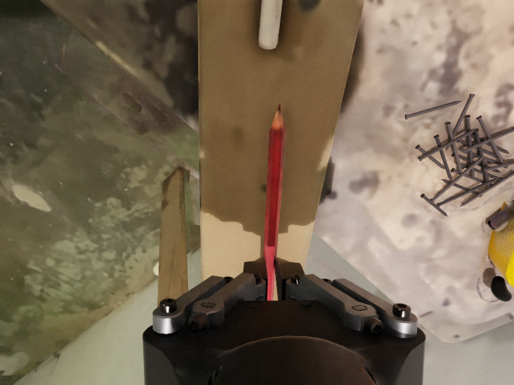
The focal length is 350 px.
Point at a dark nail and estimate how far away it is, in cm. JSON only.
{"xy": [474, 164], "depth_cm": 23.6}
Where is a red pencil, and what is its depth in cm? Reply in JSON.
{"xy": [277, 143], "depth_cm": 17.4}
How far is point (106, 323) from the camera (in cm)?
135.6
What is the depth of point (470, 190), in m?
0.25
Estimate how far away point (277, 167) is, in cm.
18.1
